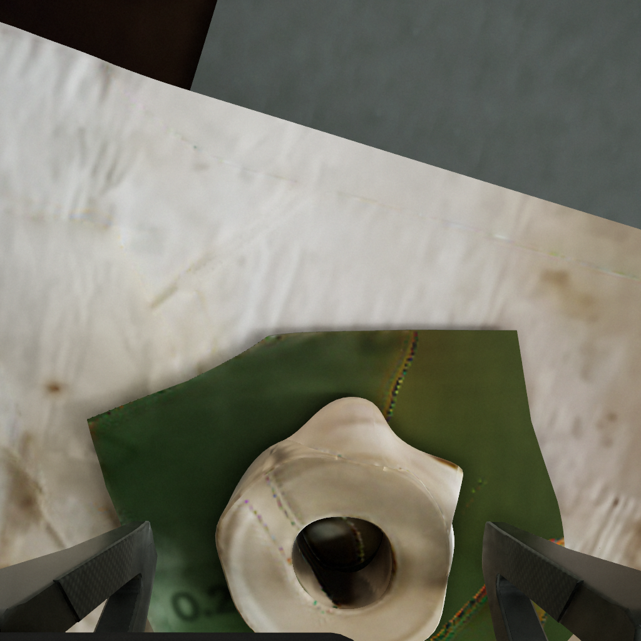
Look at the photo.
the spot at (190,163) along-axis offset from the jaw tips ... 0.020 metres
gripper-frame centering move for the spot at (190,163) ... 0.031 metres to the left and 0.092 metres up
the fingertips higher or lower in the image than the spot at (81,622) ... higher
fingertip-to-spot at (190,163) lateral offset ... 0.031 metres to the left
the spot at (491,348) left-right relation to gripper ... right
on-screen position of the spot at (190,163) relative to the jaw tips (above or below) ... above
